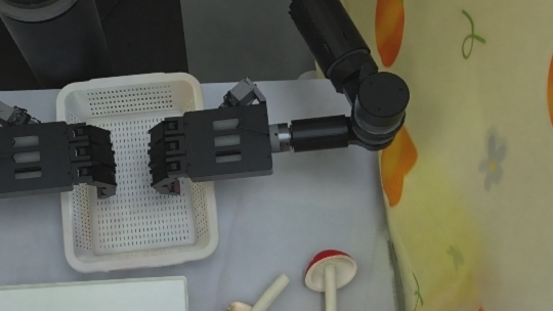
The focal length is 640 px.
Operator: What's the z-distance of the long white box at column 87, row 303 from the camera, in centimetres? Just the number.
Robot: 105.6
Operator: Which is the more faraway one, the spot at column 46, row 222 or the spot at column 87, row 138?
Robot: spot at column 46, row 222
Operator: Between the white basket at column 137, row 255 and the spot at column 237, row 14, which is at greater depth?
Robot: spot at column 237, row 14
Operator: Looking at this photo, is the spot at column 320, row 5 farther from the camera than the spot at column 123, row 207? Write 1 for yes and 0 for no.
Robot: 0
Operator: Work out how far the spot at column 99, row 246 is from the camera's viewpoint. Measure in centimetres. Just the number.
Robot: 116.8
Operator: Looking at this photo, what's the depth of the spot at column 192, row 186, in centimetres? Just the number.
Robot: 120.7
